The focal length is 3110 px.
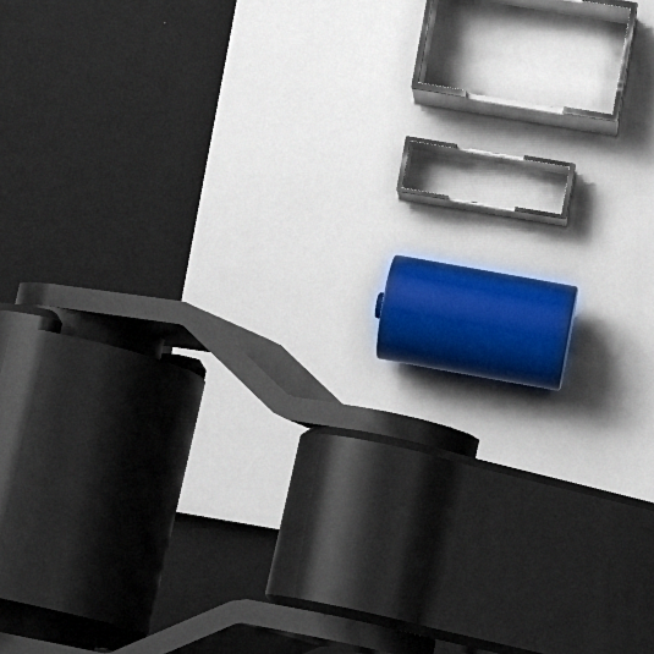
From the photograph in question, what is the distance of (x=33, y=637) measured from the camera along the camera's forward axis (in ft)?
2.235

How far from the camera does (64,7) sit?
102.1cm

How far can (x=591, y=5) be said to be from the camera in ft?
3.232

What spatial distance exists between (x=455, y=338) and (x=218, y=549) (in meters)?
0.105

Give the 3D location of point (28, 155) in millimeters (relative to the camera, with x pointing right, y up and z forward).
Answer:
(-96, 55, 1014)

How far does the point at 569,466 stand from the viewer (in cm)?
97.9

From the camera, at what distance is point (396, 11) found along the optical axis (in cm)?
100.6

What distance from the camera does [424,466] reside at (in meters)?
0.641

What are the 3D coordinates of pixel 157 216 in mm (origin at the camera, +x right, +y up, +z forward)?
(-55, 35, 1008)

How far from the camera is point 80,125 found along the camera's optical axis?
1015 mm

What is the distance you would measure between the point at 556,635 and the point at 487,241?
0.357 metres

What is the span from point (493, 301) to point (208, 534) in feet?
0.396

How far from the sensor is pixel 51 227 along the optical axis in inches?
39.76
